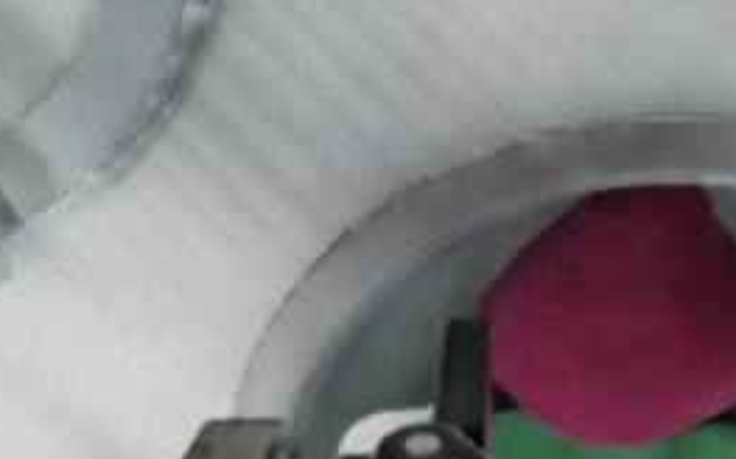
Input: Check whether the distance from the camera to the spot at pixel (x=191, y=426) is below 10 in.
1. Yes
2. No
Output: 1
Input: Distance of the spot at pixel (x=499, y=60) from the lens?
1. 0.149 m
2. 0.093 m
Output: 1
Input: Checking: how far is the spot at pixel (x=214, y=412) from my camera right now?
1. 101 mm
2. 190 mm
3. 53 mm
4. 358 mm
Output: 2
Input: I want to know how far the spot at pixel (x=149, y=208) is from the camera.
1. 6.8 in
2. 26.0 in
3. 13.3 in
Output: 1
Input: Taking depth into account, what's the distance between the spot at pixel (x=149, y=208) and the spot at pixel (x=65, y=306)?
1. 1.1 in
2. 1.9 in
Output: 1
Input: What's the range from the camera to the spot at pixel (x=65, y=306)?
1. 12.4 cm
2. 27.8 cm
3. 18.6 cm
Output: 3
